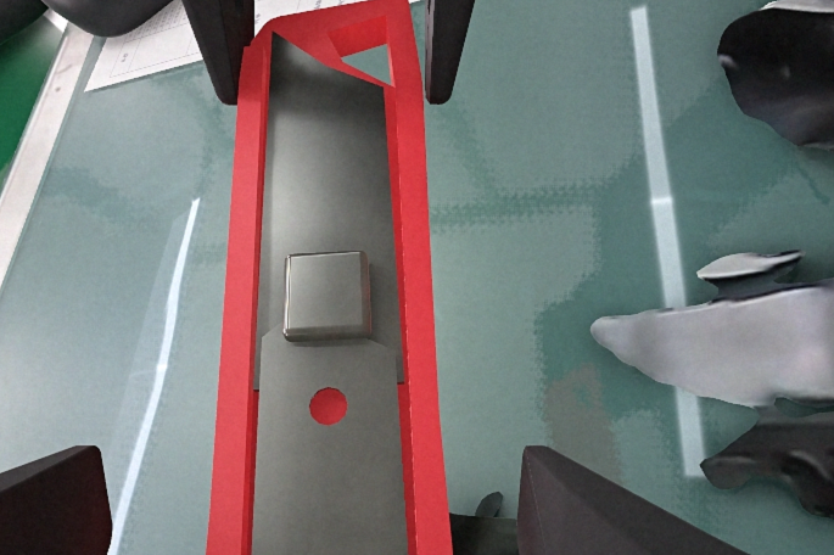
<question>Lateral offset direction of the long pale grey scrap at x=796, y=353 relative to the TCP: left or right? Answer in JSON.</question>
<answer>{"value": "right"}</answer>
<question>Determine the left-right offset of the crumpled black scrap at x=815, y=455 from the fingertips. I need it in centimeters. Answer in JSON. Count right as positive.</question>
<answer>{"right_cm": 11.7}</answer>
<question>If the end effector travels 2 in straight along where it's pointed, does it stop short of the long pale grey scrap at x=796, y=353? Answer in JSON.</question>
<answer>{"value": true}</answer>
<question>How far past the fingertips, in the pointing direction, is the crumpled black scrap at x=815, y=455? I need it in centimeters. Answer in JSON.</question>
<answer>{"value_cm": 6.4}</answer>
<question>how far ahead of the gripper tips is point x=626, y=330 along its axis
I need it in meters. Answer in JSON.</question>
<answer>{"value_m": 0.113}</answer>
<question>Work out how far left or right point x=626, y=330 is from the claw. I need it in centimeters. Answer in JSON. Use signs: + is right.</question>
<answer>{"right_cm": 8.7}</answer>
